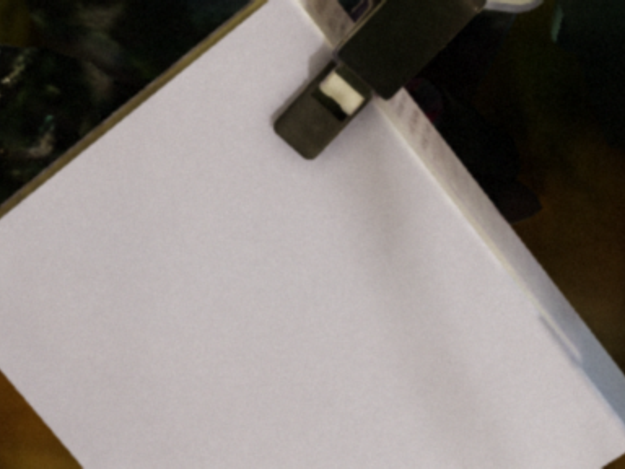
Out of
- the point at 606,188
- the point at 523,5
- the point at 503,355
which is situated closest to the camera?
the point at 503,355

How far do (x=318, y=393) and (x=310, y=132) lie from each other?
0.114m

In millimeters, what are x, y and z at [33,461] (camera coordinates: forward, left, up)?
(2291, 307, -250)

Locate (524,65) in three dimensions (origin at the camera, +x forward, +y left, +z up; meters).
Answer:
(2.567, -0.262, 0.207)

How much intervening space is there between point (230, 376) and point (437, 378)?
8.5 centimetres

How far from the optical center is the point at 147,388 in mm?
868

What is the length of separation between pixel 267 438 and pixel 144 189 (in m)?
0.118

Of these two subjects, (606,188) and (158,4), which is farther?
(606,188)

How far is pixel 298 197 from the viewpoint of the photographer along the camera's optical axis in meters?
0.831

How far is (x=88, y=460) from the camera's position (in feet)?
2.896

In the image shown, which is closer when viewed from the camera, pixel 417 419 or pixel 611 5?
pixel 417 419

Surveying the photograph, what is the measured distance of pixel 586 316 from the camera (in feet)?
7.905

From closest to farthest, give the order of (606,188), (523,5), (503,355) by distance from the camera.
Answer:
(503,355) < (523,5) < (606,188)

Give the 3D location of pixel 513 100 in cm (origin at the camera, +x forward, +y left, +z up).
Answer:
(254.3, -24.5, 16.4)

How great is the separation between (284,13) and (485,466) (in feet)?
0.678

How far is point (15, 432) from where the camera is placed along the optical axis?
2.307 m

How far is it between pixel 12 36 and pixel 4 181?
286 mm

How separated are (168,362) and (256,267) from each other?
0.057m

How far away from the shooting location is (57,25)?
94.45 inches

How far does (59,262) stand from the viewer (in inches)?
33.59

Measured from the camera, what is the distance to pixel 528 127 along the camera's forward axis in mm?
2526

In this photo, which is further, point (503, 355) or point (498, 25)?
point (498, 25)

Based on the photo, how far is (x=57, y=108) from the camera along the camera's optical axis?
227.5 cm
